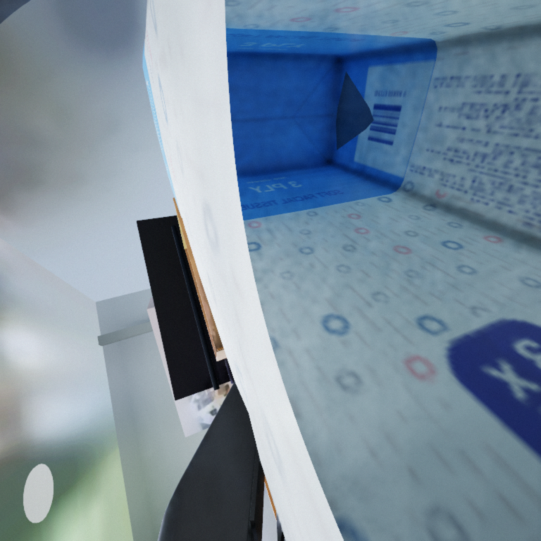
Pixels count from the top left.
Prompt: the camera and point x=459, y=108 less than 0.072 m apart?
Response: No

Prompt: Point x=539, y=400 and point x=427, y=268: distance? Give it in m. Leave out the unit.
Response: 0.059

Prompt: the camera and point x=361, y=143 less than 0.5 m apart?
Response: Yes

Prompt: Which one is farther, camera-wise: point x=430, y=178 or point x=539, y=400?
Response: point x=430, y=178

